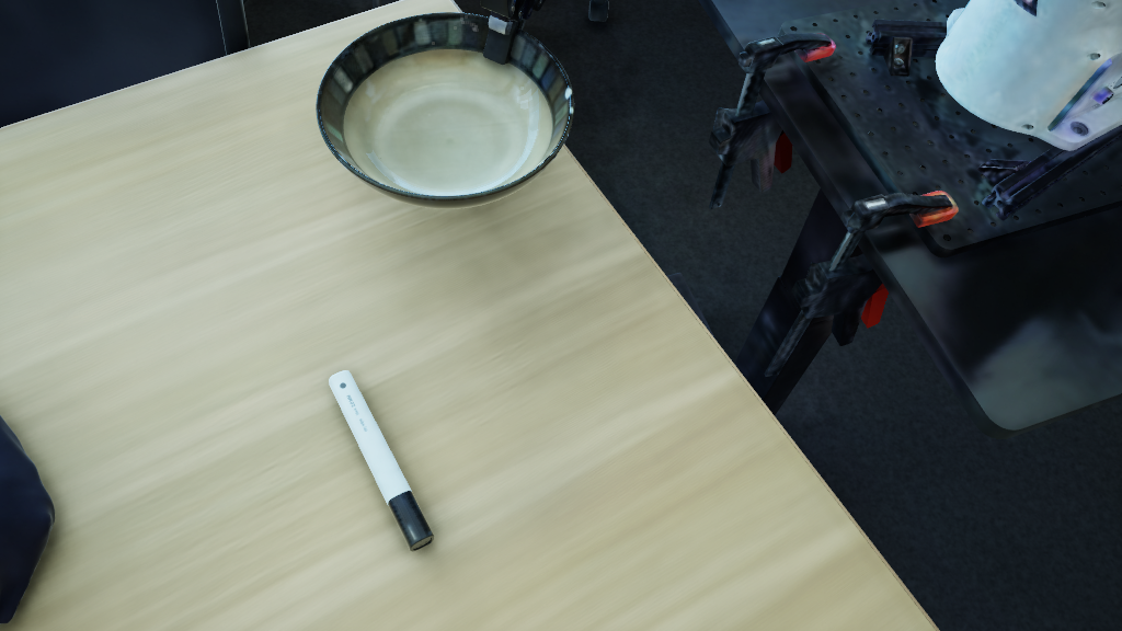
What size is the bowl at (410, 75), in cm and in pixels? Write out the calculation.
Real span: about 20.1 cm
Edge pixels: (315, 110), (573, 110)
Span in the image = 573 - 315 = 258 px
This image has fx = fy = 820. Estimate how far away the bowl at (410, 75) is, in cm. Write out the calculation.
Depth = focal length * real span / span in the image = 820 * 20.1 / 258 = 63.9 cm
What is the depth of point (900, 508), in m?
1.371
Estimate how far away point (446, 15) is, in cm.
69.7
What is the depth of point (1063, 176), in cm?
76.0
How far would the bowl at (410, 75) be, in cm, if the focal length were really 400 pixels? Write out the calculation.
Depth = focal length * real span / span in the image = 400 * 20.1 / 258 = 31.2 cm
